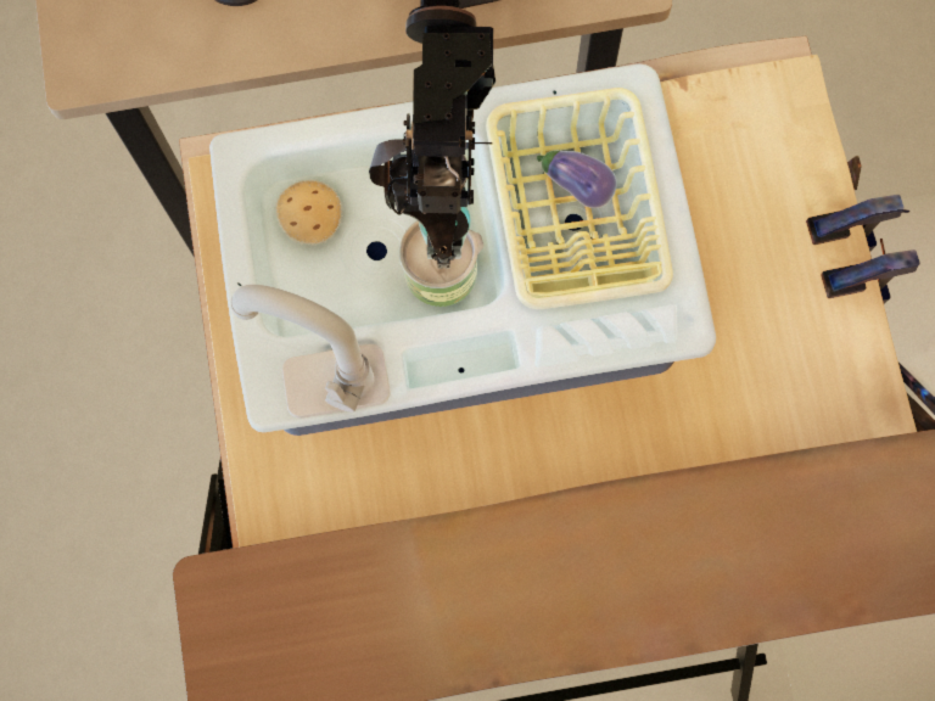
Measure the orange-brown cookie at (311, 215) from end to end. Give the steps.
Real span ≈ 5.8 cm
Endpoints: (293, 184), (327, 240)
Span in pixels = √((327 - 293)² + (240 - 184)²) = 66 px
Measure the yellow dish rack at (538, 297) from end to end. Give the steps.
Real span ≈ 18.3 cm
Endpoints: (561, 96), (597, 301)
Span in pixels = √((597 - 561)² + (301 - 96)²) = 208 px
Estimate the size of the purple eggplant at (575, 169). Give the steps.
Real span ≈ 6.6 cm
Endpoints: (553, 151), (611, 198)
Span in pixels = √((611 - 553)² + (198 - 151)²) = 75 px
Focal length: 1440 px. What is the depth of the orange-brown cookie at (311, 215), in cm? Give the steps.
Distance = focal length · real span / span in pixels = 1440 · 5.8 / 66 = 126.5 cm
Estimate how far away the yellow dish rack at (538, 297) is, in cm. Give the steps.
Distance = focal length · real span / span in pixels = 1440 · 18.3 / 208 = 126.7 cm
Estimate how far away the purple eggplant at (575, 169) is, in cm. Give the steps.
Distance = focal length · real span / span in pixels = 1440 · 6.6 / 75 = 126.7 cm
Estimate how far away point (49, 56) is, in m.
1.360
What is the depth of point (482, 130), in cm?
122.6
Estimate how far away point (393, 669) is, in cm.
110.1
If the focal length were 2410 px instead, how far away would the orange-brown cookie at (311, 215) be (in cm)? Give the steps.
Distance = focal length · real span / span in pixels = 2410 · 5.8 / 66 = 211.8 cm
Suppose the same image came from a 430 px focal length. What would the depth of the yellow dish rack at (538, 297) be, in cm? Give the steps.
Distance = focal length · real span / span in pixels = 430 · 18.3 / 208 = 37.8 cm
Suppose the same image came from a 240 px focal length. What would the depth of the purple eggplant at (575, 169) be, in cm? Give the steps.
Distance = focal length · real span / span in pixels = 240 · 6.6 / 75 = 21.1 cm
